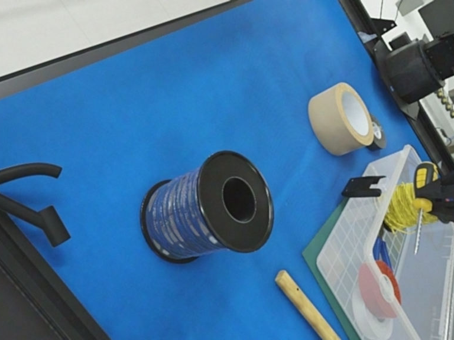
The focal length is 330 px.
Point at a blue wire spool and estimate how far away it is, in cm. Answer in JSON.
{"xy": [180, 217], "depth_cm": 25.5}
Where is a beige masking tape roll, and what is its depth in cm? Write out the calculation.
Pixel: (334, 115)
Edges: (325, 91), (355, 149)
Size in the image = √((355 − 325)² + (149 − 91)²) = 65 px
Physical size ≈ 10.6 cm
Distance = focal length × physical size / size in the image = 330 × 10.6 / 65 = 53.8 cm
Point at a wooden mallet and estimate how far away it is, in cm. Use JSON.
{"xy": [319, 321], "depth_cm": 37.6}
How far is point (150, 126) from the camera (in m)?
0.33
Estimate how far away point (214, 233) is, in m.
0.23
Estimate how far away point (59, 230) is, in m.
0.21
